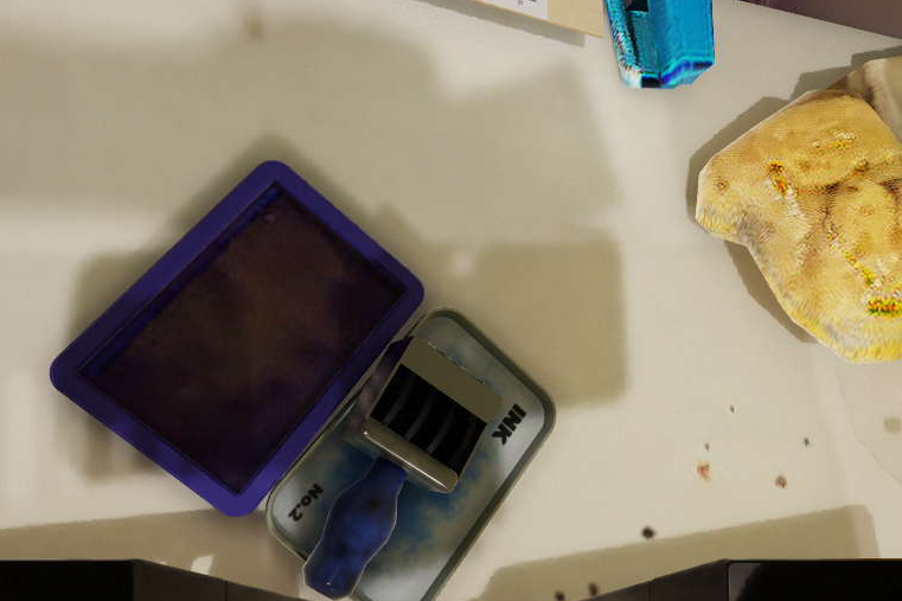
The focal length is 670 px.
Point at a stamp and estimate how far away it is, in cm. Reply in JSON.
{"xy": [445, 411], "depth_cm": 23.0}
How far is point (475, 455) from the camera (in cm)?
25.8
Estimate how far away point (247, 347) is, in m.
0.23
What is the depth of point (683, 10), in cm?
30.2
